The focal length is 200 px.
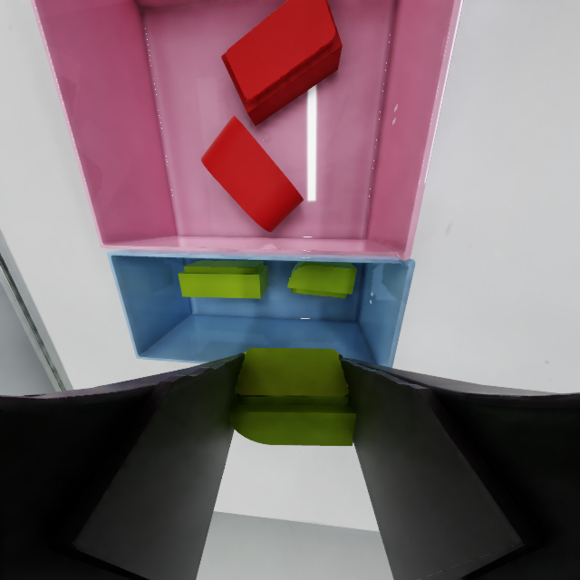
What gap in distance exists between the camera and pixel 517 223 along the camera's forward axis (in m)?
0.15

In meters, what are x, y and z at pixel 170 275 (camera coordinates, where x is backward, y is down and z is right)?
(-0.167, -0.012, -0.099)

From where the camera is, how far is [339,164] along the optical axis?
0.490 ft

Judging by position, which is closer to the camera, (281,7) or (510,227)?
(281,7)

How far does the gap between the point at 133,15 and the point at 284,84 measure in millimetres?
106

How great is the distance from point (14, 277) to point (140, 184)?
0.24 m

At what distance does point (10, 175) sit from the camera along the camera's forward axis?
0.18m

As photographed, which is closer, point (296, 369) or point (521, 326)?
point (296, 369)

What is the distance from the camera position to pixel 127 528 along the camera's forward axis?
28mm

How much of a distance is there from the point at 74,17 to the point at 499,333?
0.35 metres

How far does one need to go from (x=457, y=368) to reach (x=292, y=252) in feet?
0.70

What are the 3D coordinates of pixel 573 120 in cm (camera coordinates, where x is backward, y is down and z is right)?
(-13.2, -11.1, 18.6)

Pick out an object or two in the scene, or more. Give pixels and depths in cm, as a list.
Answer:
- yellowish green toy brick (291, 411): 7.1 cm
- red toy brick (264, 53): 11.4 cm

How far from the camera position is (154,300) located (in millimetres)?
150

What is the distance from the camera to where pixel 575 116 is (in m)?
0.13

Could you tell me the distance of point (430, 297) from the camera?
179 mm

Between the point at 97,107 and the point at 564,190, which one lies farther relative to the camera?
the point at 564,190

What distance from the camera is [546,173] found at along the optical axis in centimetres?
14.3
